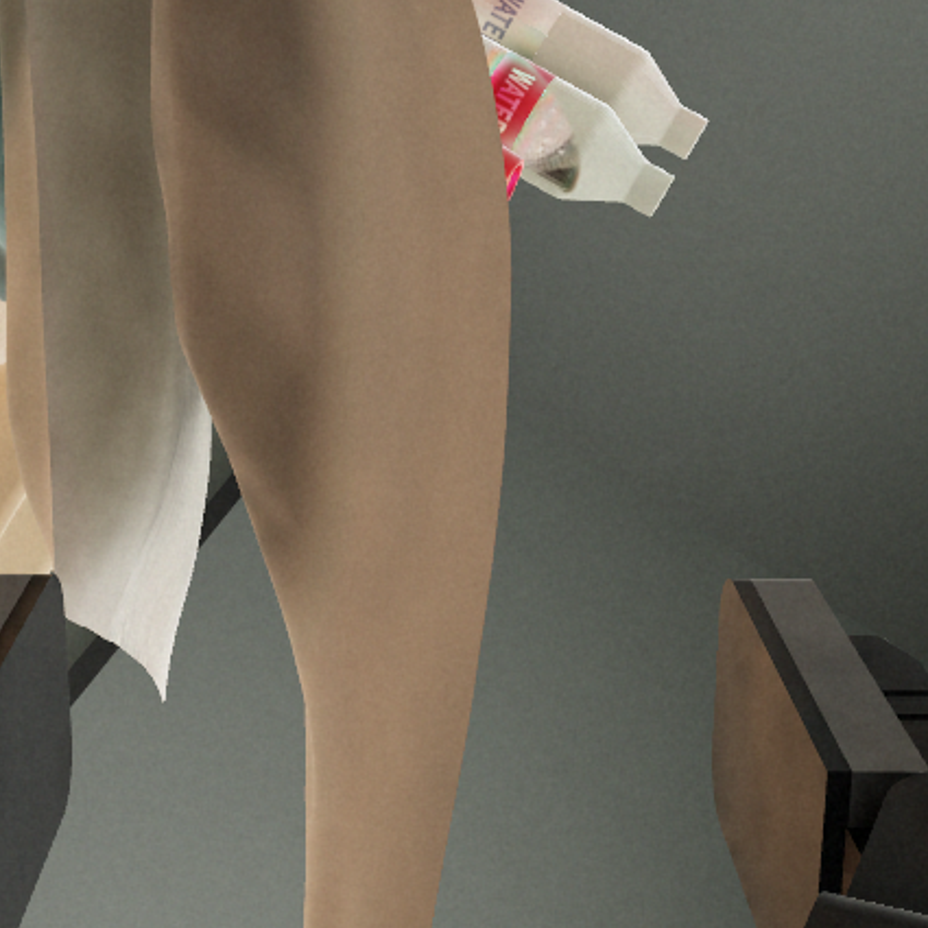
Query: Right or left: which way to slide the gripper toward pixel 16,143? Tell me briefly.
Result: Going by the photo, left.
Query: Looking at this frame, how far are the fingertips from the plastic bag near 378,193? A rough figure will do. Tell me briefly.
Result: 7 cm in a straight line.
Query: how far to pixel 315,887 from the fingertips
A rough figure will do. Answer in a sentence.
Result: I'd put it at 6 cm.
Query: distance camera pixel 16,143
A rough figure will do. Tell me briefly.
Result: Maybe 26 cm.
